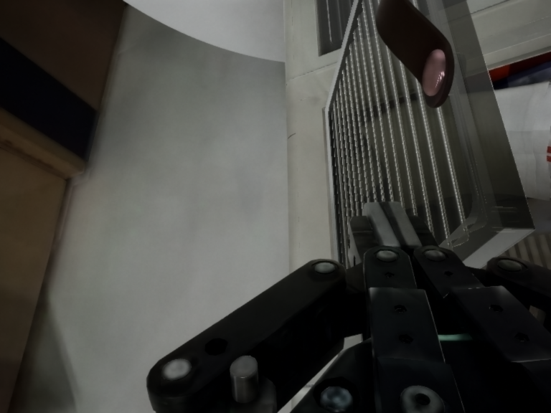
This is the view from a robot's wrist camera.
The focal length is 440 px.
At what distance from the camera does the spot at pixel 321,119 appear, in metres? The spot at pixel 321,119 sits about 0.369 metres away.
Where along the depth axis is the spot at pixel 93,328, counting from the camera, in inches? It's 33.7 inches away.
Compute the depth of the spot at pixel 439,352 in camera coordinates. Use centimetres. About 7.9 centimetres.
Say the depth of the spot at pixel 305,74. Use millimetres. Maybe 401 millimetres.
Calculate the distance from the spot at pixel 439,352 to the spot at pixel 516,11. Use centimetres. Around 33.5 centimetres, point to point.
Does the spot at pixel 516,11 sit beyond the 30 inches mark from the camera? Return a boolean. false
